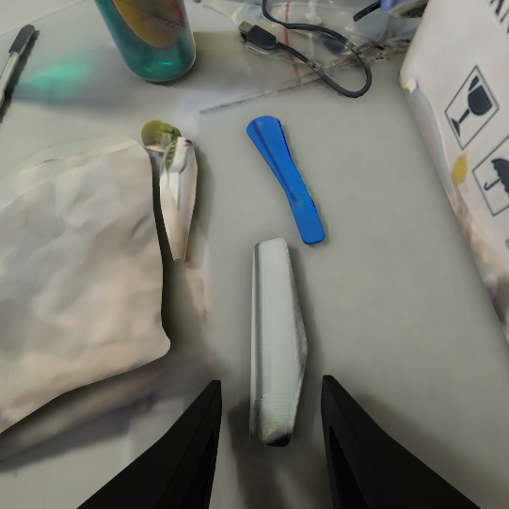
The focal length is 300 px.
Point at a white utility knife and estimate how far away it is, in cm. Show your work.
Location: (270, 426)
Edges: (277, 446), (281, 238)
Size in pixels = √((281 - 277)² + (446 - 238)²) = 208 px
Physical size ≈ 7.4 cm
Depth = focal length × physical size / size in pixels = 300 × 7.4 / 208 = 10.7 cm
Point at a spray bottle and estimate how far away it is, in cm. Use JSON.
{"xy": [160, 18], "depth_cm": 13.7}
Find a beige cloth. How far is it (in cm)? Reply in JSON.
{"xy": [59, 214], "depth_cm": 13.0}
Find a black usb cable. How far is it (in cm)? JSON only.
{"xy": [253, 35], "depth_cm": 17.1}
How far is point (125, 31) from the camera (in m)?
0.14
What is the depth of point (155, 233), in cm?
12.7
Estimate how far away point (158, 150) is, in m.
0.14
